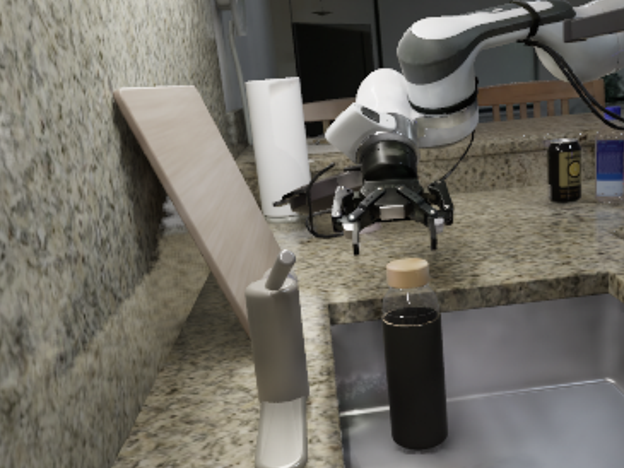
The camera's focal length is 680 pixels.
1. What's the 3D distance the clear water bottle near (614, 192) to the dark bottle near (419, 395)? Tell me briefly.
It's about 70.9 centimetres.
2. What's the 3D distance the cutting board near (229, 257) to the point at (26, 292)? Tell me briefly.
It's about 34.6 centimetres.
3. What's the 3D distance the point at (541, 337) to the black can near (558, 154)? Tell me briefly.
It's about 50.4 centimetres.
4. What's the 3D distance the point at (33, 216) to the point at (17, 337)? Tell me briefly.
It's about 8.4 centimetres.
